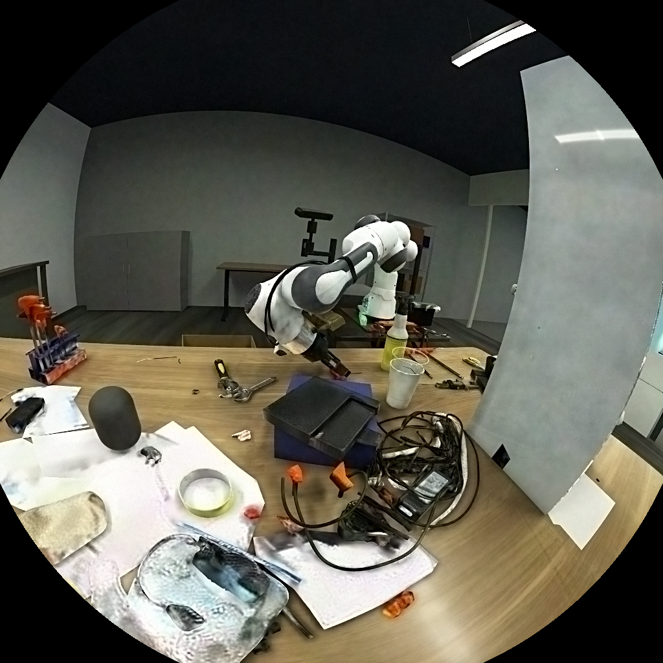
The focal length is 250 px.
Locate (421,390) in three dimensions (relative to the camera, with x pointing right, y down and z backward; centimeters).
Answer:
(26.8, 17.6, -69.9)

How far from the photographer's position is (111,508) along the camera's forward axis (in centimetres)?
20.1

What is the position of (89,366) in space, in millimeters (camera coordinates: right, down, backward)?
(-740, 106, -507)

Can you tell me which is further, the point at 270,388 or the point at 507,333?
the point at 270,388

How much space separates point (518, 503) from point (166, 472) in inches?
24.93

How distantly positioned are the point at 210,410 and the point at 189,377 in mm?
162

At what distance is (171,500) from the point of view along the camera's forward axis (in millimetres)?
263

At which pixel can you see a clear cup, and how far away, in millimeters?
[410, 355], 627 millimeters

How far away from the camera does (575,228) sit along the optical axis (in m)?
0.257

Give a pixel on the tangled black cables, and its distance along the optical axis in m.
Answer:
(375, 528), 0.274 m

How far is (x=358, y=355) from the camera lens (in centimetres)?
89.2

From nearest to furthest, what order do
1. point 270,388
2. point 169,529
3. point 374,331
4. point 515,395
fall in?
point 169,529
point 515,395
point 270,388
point 374,331

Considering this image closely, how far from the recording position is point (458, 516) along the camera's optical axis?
0.977 ft

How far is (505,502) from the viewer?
1.015 feet

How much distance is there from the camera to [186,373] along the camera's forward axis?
1.995ft

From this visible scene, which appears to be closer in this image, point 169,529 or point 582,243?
point 169,529

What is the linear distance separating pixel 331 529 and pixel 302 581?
9.7 cm

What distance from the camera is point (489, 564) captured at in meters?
0.200

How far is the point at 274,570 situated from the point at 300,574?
32mm

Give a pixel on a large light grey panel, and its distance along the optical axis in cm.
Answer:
[549, 335], 33.1 cm
